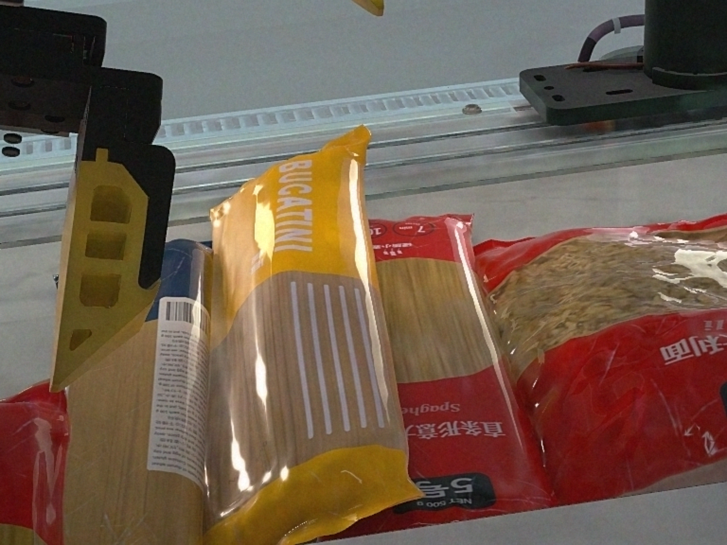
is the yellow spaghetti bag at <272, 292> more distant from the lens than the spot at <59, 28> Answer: Yes.
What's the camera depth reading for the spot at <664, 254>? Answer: 25 in.
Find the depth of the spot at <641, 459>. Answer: 20 in.
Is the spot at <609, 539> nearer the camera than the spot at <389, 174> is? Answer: Yes.
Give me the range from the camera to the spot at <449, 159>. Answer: 33 in.
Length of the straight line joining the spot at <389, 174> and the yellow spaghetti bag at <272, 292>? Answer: 10 in.
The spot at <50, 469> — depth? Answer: 17 in.
